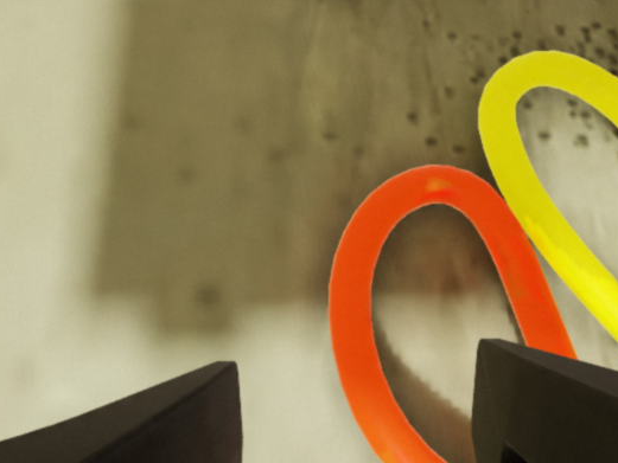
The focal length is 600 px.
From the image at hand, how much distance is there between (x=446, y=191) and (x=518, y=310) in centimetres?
3.1

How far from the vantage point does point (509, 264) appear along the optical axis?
12.7 centimetres

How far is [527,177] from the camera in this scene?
0.135m

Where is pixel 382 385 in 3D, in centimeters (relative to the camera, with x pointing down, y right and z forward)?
(3.0, 1.4, 11.5)

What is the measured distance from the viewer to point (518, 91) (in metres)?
0.146

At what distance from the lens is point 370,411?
0.112 meters

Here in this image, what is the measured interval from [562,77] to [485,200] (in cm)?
4.4

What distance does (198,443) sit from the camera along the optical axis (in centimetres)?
5.8

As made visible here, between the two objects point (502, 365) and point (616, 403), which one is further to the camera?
point (502, 365)

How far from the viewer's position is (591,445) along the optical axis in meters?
0.041

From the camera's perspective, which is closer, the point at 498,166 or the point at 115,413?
the point at 115,413

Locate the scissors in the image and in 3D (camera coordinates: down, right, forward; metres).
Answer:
(533, 291), at (0.013, 0.047, 0.124)

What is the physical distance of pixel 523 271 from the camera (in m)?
0.125

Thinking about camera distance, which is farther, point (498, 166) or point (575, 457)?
point (498, 166)

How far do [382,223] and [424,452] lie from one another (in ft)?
0.155

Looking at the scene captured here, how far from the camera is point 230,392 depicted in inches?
2.88

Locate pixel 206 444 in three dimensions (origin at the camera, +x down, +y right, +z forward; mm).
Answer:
(22, -10, 61)
